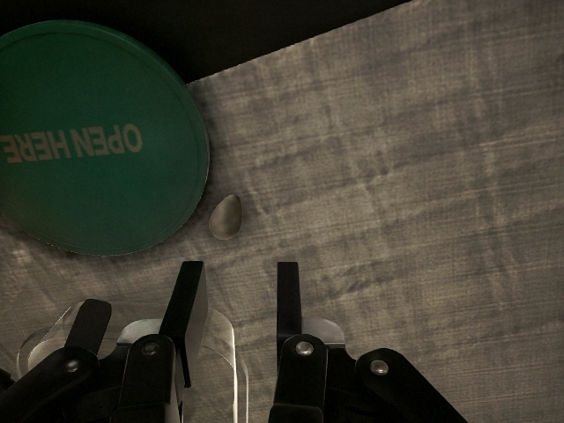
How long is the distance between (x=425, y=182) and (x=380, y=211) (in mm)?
20

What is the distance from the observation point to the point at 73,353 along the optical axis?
128 millimetres

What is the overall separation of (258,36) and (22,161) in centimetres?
9.5

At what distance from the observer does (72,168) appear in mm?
183

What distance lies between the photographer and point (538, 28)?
16.5 cm

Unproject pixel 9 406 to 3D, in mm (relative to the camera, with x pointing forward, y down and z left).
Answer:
(114, 44, 61)

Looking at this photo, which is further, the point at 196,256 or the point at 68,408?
the point at 196,256

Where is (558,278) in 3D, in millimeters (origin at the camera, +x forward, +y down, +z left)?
(213, 28, -116)

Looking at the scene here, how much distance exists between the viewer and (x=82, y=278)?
21.5 centimetres

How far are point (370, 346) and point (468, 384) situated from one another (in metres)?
0.06

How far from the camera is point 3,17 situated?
0.546 ft

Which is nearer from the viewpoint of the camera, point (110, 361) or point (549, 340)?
point (110, 361)

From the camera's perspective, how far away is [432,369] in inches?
9.41

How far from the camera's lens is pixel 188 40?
6.68 inches

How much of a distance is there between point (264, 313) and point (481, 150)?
11.1 cm

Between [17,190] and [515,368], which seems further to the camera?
[515,368]

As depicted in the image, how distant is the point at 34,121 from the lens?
175 millimetres
